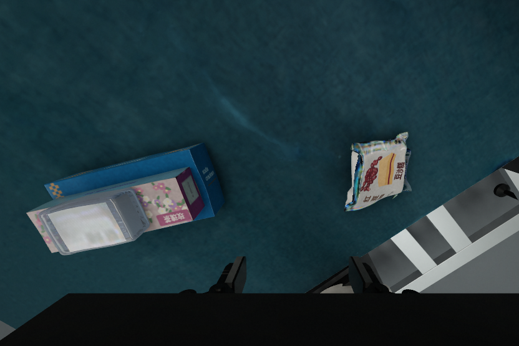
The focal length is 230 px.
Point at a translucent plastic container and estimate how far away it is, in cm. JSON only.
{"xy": [90, 224], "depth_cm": 23.8}
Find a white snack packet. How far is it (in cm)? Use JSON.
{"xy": [372, 167], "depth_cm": 30.1}
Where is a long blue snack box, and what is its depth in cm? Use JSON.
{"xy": [169, 159], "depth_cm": 29.1}
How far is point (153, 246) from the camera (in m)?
0.388
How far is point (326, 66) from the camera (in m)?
0.302
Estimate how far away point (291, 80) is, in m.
0.307
